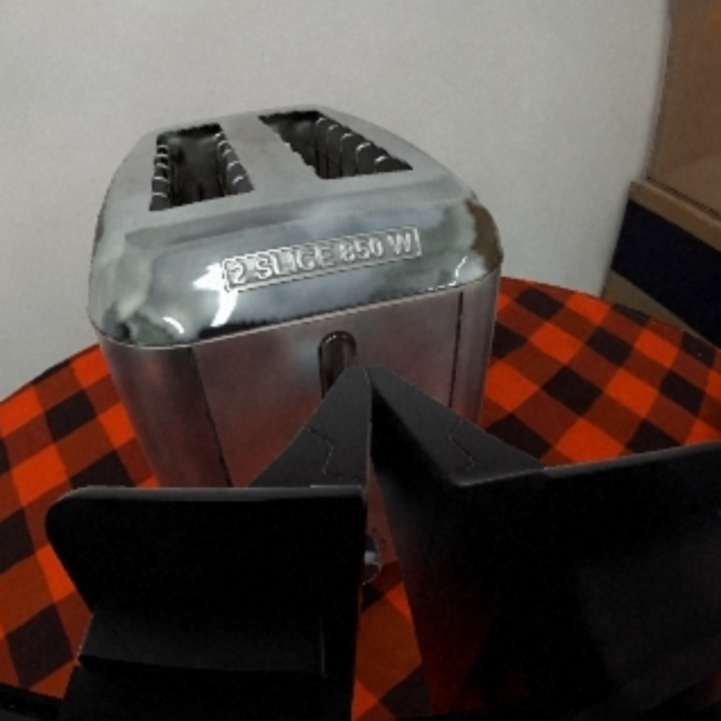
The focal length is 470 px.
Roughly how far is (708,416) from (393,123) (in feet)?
1.415

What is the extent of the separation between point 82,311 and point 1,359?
0.392 feet

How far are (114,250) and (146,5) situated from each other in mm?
348

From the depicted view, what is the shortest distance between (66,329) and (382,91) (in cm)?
43.5

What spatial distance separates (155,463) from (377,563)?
103 mm

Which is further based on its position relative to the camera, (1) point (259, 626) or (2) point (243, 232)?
(2) point (243, 232)

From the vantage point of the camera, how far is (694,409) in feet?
1.068

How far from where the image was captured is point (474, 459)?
2.47 inches

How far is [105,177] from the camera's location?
1.229 feet

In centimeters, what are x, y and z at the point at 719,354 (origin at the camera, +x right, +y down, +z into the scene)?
(36.5, -0.6, 37.9)

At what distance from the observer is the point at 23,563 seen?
0.217 meters

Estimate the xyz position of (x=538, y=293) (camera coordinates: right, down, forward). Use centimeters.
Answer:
(17.9, -6.6, 44.5)

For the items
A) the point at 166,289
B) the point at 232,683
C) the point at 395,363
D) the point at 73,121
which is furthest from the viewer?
the point at 73,121

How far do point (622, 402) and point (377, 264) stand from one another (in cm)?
29.5

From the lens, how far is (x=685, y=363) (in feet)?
1.207

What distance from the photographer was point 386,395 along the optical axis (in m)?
0.087

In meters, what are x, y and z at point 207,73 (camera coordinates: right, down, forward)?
(-0.134, -0.268, 0.362)

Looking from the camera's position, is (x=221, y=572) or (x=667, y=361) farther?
(x=667, y=361)

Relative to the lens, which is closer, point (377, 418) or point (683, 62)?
point (377, 418)

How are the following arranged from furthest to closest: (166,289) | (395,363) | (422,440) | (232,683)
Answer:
1. (395,363)
2. (166,289)
3. (422,440)
4. (232,683)

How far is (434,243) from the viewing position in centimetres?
13.2

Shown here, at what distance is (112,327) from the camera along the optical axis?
0.387ft

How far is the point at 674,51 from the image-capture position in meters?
0.557
